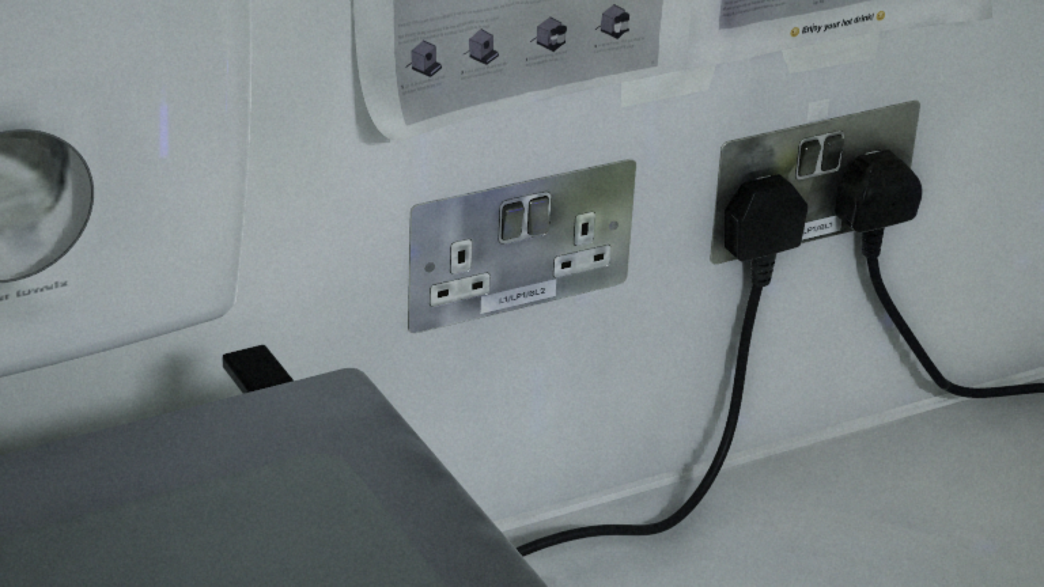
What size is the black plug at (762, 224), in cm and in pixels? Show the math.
True size ≈ 5.6 cm
Edge pixels: (736, 257), (793, 186)
Size in the image = sqrt((793 - 736)^2 + (257 - 186)^2) = 91 px
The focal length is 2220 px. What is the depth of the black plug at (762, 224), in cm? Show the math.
Distance = focal length * true size / size in the image = 2220 * 5.6 / 91 = 136.6 cm
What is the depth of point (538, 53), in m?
1.233
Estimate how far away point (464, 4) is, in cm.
119.5
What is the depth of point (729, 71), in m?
1.307
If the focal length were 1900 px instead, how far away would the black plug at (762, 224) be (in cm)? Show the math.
Distance = focal length * true size / size in the image = 1900 * 5.6 / 91 = 116.9 cm
